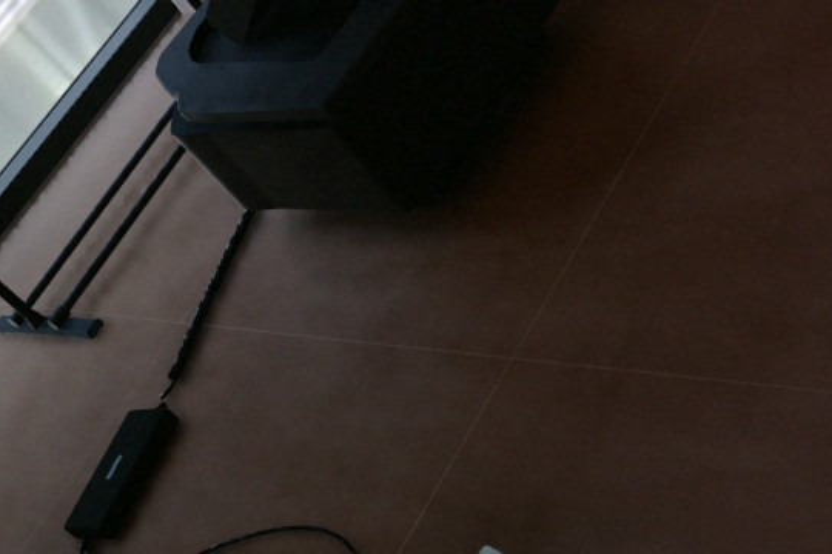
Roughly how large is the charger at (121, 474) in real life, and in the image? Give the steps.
True size ~ 25.3 cm
Edge pixels: (80, 548), (162, 401)
Apparent size = sqrt((162 - 80)**2 + (548 - 401)**2) = 168 px
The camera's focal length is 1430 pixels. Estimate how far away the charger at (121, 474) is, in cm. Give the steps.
Depth = focal length * true size / apparent size = 1430 * 25.3 / 168 = 215.4 cm
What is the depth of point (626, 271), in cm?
172.3
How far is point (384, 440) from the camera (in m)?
1.80
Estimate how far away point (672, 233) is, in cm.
171.7
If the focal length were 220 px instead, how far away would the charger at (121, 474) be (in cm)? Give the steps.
Depth = focal length * true size / apparent size = 220 * 25.3 / 168 = 33.1 cm
